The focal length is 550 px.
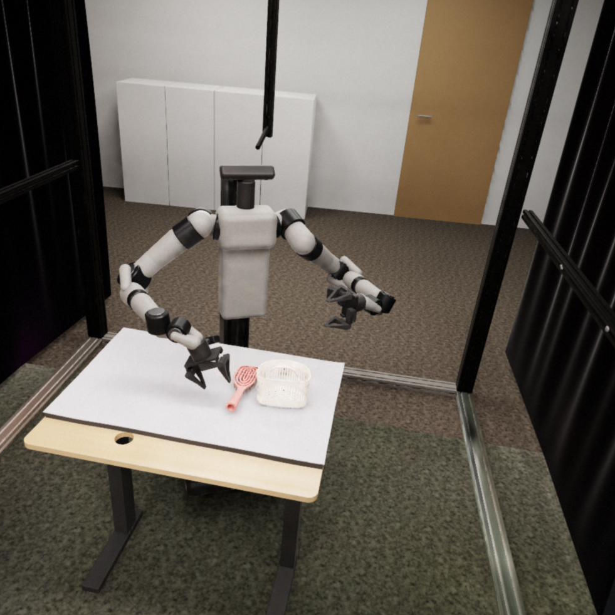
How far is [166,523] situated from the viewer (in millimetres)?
2052

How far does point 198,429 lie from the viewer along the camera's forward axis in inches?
59.99

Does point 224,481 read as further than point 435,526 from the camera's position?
No

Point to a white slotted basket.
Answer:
(267, 401)

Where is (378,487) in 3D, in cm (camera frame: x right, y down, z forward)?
(30.1, 75.8, 230.6)

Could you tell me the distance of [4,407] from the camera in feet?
8.386

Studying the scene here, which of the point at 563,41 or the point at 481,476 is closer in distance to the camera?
the point at 563,41

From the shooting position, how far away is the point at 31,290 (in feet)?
9.085

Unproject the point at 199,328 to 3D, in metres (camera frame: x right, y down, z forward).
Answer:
(-0.661, 0.131, 3.351)

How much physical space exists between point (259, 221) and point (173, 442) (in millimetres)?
755

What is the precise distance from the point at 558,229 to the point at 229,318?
65.94 inches

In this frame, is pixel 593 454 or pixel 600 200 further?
pixel 600 200

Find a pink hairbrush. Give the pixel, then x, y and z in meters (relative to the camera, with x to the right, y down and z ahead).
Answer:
(231, 405), at (-0.223, 0.287, 1.605)

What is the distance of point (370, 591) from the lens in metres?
1.875

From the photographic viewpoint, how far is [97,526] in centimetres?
201.4

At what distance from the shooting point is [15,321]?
2.691 metres

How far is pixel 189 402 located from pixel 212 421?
115 mm

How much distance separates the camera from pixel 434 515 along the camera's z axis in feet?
7.201

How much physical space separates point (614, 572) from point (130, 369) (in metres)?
1.665
